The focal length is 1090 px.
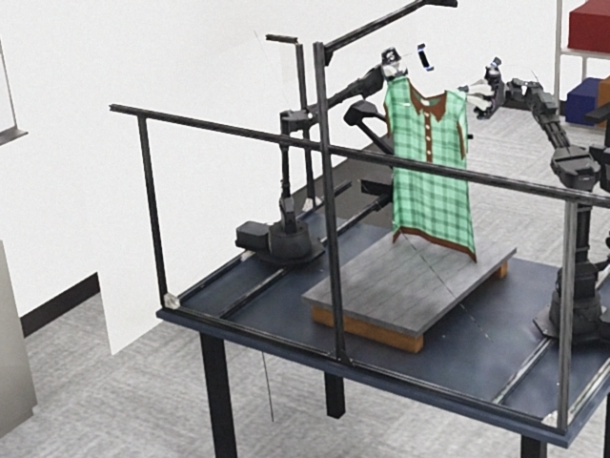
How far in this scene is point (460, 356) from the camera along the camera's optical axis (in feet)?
9.300

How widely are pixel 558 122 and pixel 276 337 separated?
93.5 centimetres

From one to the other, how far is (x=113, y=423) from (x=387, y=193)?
1.294m

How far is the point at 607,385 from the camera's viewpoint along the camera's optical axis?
267.4 cm

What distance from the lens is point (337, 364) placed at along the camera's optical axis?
111.48 inches

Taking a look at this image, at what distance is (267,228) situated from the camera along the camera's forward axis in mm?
3427

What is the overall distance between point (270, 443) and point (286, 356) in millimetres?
956

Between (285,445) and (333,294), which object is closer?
(333,294)

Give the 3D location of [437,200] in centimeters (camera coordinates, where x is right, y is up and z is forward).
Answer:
(37.9, 8.0, 311.0)

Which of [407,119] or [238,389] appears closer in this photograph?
[407,119]

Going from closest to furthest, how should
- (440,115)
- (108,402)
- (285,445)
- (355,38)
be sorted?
(355,38), (440,115), (285,445), (108,402)

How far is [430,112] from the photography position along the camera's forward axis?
295.9cm

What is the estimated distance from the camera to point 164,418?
3.955 meters

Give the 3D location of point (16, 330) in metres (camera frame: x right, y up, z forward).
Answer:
(-1.020, -0.359, 3.861)

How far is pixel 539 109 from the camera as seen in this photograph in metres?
2.864

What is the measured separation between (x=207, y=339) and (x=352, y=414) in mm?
924

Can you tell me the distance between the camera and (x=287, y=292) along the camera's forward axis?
3208 millimetres

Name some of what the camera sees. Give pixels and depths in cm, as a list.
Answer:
- shirt dress [415,133]: 305.1 cm
